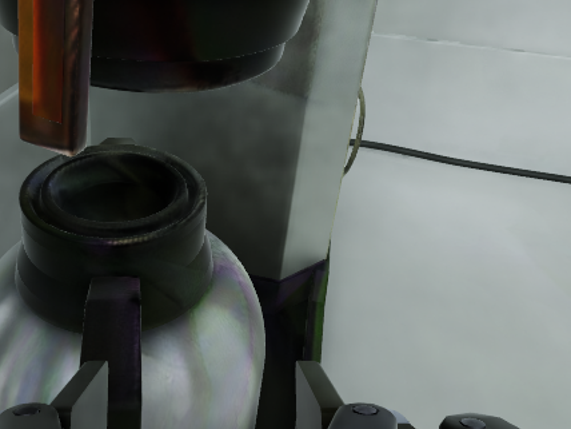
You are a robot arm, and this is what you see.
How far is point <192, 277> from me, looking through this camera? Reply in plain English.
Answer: It's 0.264 m away.
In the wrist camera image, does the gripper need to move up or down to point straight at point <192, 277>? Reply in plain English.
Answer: Head up to aim at point <192, 277>.
